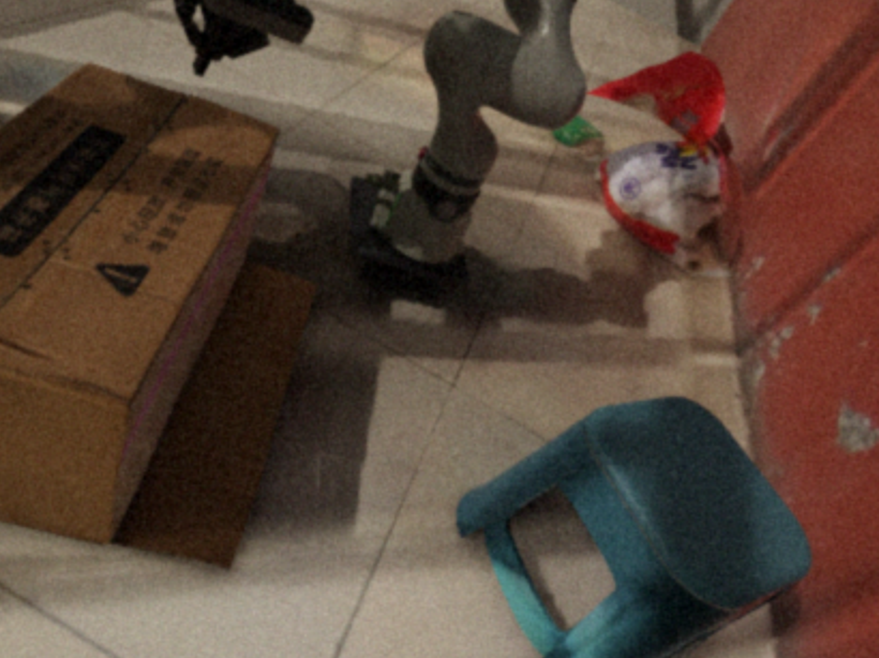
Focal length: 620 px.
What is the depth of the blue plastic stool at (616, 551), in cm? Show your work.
True size ~ 35.4 cm
Edges: (515, 617), (753, 463)
Size in the image = sqrt((753 - 515)**2 + (617 - 463)**2) = 283 px
Distance from the camera = focal length * true size / size in the image = 620 * 35.4 / 283 = 77.6 cm
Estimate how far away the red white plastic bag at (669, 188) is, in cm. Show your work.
True size ~ 57.9 cm
Edges: (647, 68), (684, 269)
Size in the image = sqrt((684 - 647)**2 + (269 - 68)**2) = 204 px
Distance from the camera = focal length * true size / size in the image = 620 * 57.9 / 204 = 176.0 cm
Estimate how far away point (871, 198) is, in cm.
132.8
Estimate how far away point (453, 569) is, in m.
0.838
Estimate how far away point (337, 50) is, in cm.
190.3
